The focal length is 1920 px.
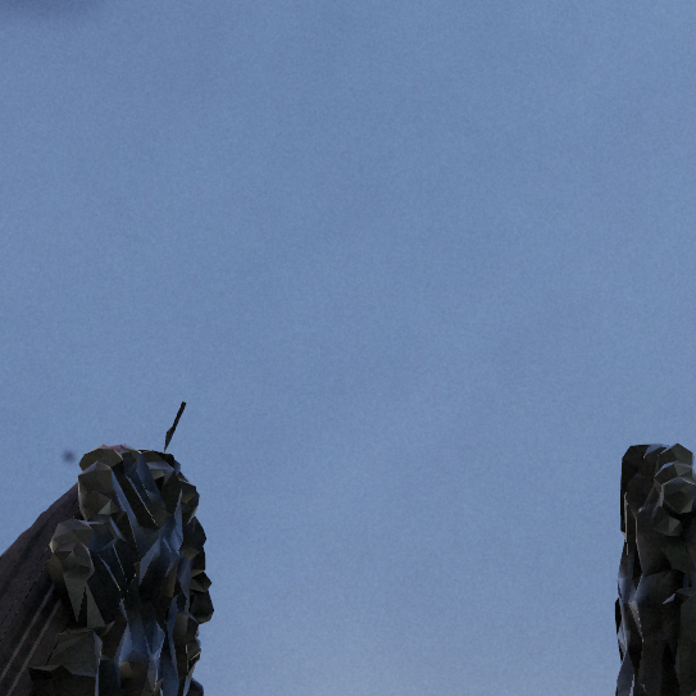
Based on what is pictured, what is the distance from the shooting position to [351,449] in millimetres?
313

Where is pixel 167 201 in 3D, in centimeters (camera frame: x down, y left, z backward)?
(-2.3, 2.9, -30.4)

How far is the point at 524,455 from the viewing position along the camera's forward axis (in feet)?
1.025

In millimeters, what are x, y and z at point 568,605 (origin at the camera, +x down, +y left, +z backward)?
(42, -36, -319)

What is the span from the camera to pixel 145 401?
1.025 feet

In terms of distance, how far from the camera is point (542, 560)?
317 millimetres

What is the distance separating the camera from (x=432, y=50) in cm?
29.6

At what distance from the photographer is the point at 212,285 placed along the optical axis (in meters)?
0.307

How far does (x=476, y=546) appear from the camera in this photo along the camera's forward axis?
31.7 centimetres

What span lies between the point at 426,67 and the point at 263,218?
35 millimetres

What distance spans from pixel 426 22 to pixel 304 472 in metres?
0.076

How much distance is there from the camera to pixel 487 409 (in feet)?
1.019

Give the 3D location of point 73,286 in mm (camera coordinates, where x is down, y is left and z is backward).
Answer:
(-10, 44, -308)

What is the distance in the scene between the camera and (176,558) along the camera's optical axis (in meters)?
0.092

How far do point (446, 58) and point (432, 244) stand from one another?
3.0 centimetres
